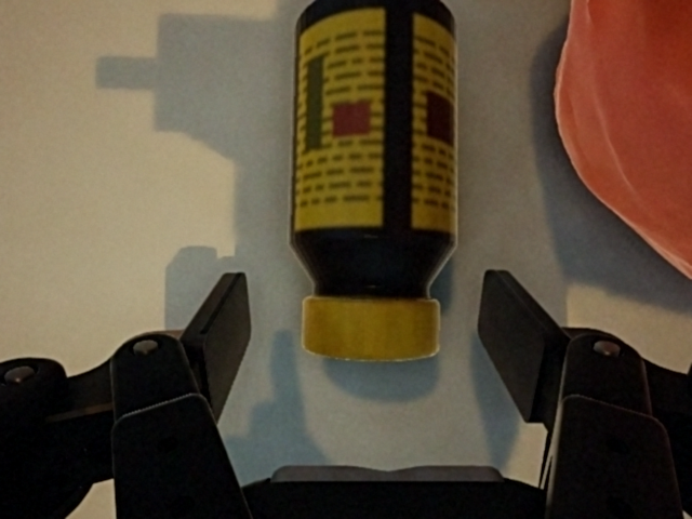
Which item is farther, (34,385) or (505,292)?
(505,292)

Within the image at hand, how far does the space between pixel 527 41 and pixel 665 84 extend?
93 mm

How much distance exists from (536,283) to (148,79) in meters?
0.169

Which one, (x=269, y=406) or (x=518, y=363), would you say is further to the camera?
(x=269, y=406)

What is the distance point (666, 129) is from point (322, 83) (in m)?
0.081

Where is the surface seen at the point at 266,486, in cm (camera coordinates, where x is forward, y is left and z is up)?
(5.1, 1.0, -2.8)

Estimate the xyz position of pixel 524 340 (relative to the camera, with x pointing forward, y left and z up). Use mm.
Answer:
(90, -39, -18)

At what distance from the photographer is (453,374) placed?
0.507 ft

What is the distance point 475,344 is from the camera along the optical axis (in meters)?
0.155

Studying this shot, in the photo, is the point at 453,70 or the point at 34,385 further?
the point at 453,70

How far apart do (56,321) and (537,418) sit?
164mm

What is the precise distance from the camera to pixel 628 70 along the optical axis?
3.70 inches

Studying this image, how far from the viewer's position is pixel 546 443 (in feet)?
0.271

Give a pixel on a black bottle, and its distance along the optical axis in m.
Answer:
[362,109], 0.107 m

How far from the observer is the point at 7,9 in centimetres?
16.3

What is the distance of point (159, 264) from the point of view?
0.157 metres

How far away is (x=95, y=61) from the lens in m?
0.162

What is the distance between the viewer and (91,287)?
0.156m
